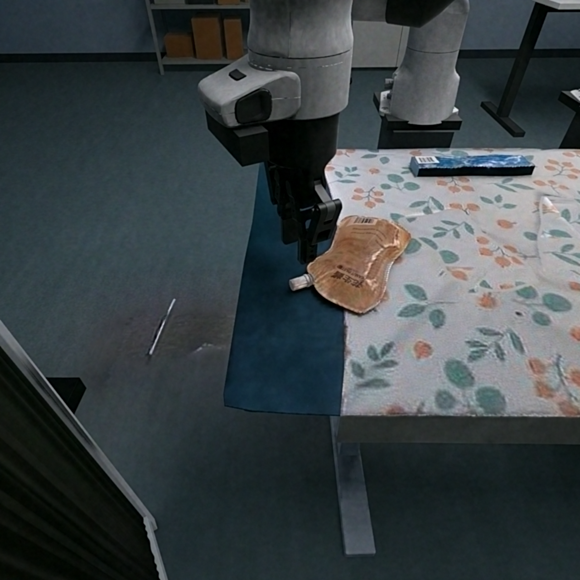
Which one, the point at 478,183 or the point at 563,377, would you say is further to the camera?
the point at 478,183

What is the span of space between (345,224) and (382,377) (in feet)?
0.878

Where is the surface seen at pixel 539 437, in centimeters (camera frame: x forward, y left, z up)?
(41.8, -26.9, -15.9)

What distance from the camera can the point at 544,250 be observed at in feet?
1.895

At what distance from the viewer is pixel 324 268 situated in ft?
1.696

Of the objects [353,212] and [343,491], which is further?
[343,491]

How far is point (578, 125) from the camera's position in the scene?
0.996 meters

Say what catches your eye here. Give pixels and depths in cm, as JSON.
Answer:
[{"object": "brown spouted pouch", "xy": [360, 267], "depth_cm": 51.5}, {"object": "long blue box", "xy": [452, 168], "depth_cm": 72.9}]

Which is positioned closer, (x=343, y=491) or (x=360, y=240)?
(x=360, y=240)

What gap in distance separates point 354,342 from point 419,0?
0.331 m

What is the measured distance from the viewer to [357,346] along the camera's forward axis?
450 millimetres

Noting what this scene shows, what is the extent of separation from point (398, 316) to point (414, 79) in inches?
24.67

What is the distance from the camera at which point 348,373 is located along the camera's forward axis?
1.390ft

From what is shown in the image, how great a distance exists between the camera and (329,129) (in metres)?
0.350

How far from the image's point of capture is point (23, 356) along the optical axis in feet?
1.599

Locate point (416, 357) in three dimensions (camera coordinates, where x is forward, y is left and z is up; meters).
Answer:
(0.439, -0.142, -0.076)

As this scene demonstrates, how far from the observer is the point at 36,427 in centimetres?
46.4

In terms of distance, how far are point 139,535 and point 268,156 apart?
0.801 meters
